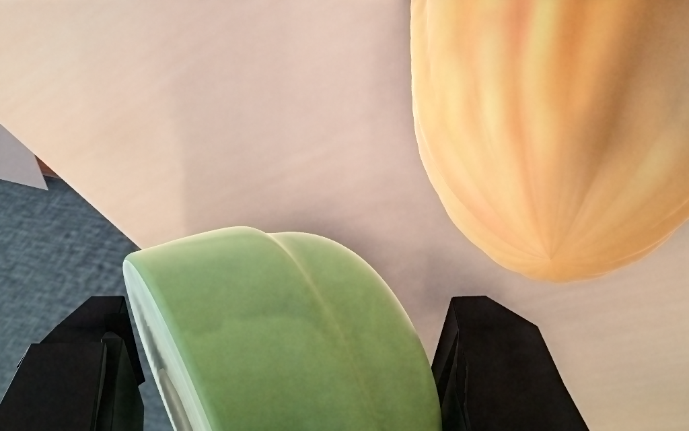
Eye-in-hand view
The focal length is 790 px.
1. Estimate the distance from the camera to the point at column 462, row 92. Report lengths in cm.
7 cm
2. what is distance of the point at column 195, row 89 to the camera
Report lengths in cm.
11 cm
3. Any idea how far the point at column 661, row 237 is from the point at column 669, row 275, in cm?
5 cm
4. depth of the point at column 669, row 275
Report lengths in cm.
11 cm
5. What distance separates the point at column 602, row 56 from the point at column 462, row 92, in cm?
1 cm
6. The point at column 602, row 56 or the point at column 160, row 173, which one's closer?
the point at column 602, row 56
